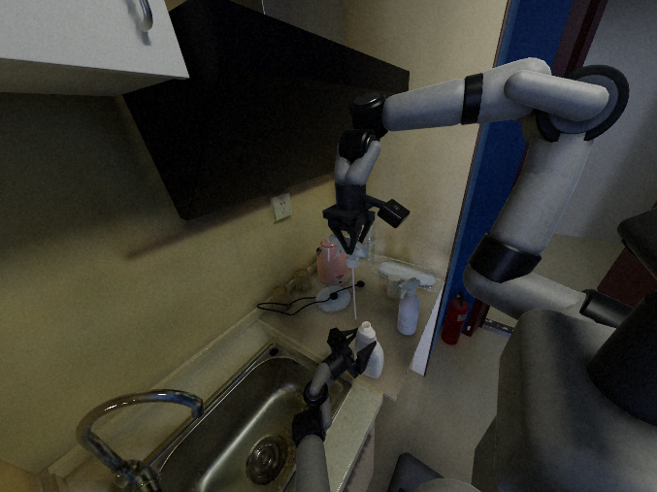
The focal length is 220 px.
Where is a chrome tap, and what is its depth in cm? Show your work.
Pixel: (142, 474)
Opposite edges: (123, 458), (141, 485)
Size in pixels = sqrt((141 - 123)**2 + (485 - 458)**2) = 32 px
Real size ~ 6.8 cm
Distance = focal length * real size / size in pixels = 220 * 6.8 / 32 = 46.8 cm
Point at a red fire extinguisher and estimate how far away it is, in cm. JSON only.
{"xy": [449, 331], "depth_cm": 161.2}
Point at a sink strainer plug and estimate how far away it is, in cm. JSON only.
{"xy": [264, 460], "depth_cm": 65.9}
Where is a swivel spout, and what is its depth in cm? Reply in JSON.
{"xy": [171, 395], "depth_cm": 38.5}
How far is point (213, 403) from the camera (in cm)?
65.2
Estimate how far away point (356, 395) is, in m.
0.65
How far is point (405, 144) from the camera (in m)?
0.88
